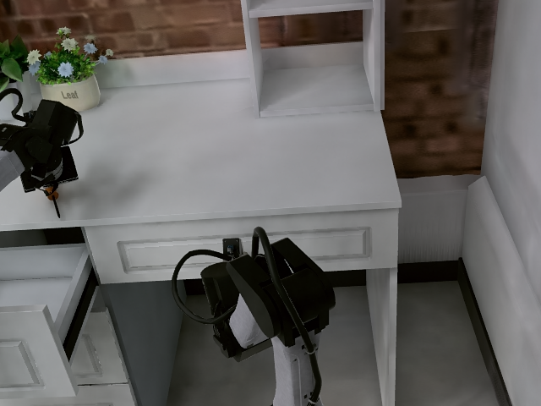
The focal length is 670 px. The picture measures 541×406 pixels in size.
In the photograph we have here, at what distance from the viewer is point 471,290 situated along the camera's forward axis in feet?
6.594

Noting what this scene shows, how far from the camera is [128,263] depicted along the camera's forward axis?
137.2 cm

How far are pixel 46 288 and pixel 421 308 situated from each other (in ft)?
3.790

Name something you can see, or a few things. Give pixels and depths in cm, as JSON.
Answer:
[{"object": "flowers", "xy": [83, 79], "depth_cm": 170.4}, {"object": "white shelf hutch", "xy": [318, 75], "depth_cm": 171.8}]

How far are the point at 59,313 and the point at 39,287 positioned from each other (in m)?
0.226

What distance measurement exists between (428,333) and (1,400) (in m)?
1.186

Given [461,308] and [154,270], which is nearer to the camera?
[154,270]

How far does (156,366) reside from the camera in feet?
5.910

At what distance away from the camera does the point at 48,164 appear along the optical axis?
1178 mm

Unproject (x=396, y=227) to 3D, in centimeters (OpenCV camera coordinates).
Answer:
(24.4, 4.6, 130.2)

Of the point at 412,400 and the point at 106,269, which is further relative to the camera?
the point at 412,400

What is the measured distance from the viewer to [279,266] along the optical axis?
913 mm

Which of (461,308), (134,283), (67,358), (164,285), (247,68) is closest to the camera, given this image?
(67,358)

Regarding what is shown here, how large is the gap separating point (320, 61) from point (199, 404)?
98.9cm

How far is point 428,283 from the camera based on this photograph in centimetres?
218.6

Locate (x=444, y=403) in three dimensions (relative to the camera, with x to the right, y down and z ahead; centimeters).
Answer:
(46.2, 53.4, 179.6)

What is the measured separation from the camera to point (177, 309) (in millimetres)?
2099

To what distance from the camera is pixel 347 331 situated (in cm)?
204.6
